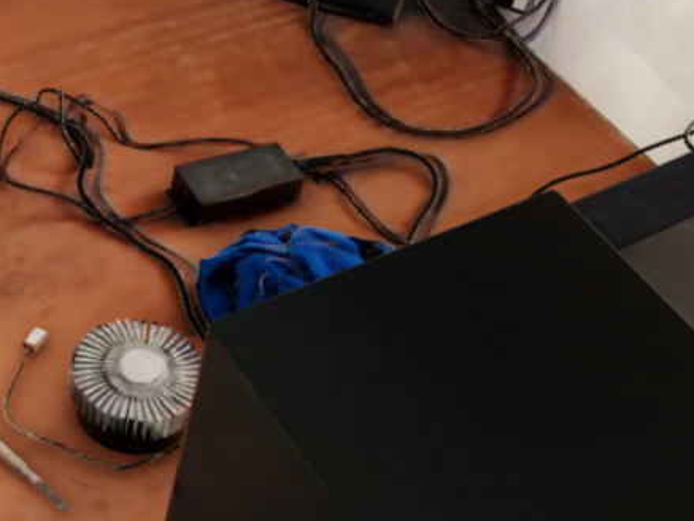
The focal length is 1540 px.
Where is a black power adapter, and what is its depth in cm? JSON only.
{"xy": [254, 188], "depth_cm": 120.5}
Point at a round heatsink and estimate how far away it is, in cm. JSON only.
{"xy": [145, 413], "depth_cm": 100.8}
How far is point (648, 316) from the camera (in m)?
0.751
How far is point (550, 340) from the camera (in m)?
0.728
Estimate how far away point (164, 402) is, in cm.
101.5
